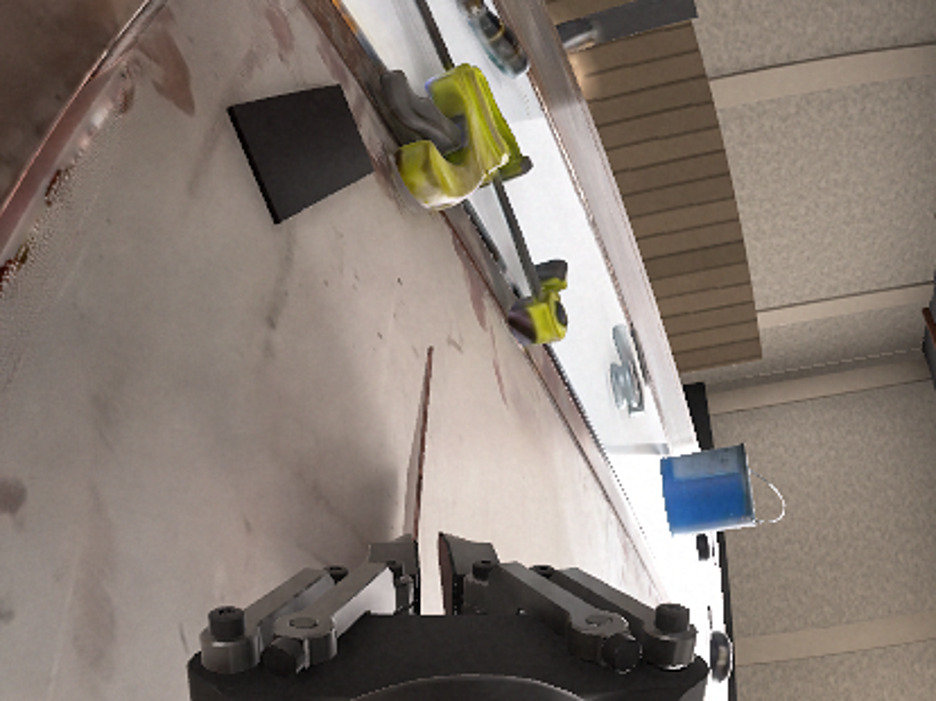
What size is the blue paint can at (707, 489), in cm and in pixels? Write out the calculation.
True size: about 15.3 cm
Edge pixels: (701, 450), (715, 531)
Size in the image = sqrt((715 - 701)^2 + (531 - 450)^2) = 82 px
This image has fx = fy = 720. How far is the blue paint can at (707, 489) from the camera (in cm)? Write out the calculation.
Depth = focal length * true size / size in the image = 720 * 15.3 / 82 = 134.3 cm
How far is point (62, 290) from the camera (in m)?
0.171
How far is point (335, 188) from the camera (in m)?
0.314
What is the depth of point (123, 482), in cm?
18.5
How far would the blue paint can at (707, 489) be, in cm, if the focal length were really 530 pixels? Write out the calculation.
Depth = focal length * true size / size in the image = 530 * 15.3 / 82 = 98.9 cm
